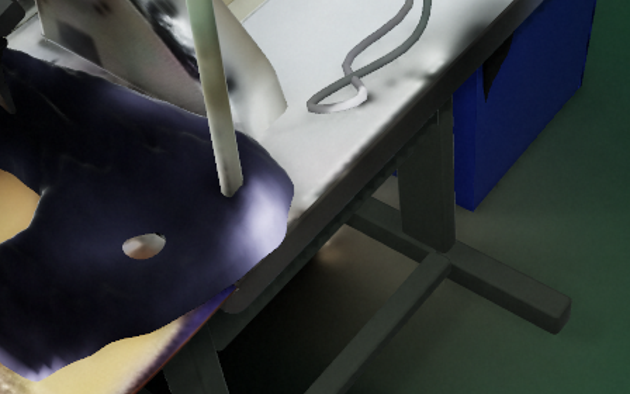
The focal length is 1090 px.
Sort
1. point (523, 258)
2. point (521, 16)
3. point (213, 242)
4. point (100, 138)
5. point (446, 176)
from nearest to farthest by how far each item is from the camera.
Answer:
point (213, 242) < point (100, 138) < point (521, 16) < point (446, 176) < point (523, 258)

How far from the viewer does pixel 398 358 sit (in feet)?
5.63

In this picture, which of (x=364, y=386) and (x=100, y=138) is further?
(x=364, y=386)

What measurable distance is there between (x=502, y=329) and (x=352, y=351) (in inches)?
9.68

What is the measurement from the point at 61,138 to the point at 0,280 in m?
0.15

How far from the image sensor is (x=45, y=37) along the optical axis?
113.8cm

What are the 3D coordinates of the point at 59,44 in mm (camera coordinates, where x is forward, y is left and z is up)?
(1126, 267, 160)

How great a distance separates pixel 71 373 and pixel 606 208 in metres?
1.23

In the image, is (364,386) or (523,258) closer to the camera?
(364,386)

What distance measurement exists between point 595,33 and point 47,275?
60.19 inches

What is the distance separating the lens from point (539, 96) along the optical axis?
6.273ft

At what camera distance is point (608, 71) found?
2096 millimetres

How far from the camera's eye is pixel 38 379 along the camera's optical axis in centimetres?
86.0

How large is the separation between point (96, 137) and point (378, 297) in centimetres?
88.9

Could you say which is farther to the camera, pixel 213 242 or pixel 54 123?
pixel 54 123

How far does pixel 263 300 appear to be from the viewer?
53.74 inches

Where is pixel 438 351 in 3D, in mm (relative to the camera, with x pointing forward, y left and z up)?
(1718, -190, -239)

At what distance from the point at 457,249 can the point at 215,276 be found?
3.134 ft

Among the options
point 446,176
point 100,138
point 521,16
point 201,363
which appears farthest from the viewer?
point 446,176

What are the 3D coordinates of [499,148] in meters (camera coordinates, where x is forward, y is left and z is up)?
(1.867, -0.311, 0.082)

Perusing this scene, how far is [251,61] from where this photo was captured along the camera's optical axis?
99.5 centimetres

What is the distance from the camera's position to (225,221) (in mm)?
900

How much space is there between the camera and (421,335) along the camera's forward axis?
5.710 ft
